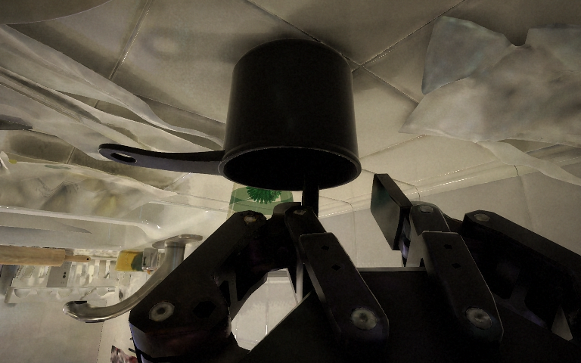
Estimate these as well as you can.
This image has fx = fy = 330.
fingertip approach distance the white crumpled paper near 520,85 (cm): 4.3
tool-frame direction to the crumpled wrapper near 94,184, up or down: down
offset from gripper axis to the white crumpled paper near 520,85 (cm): right: 10.7 and up: 4.7
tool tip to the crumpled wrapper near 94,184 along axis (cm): 20.5
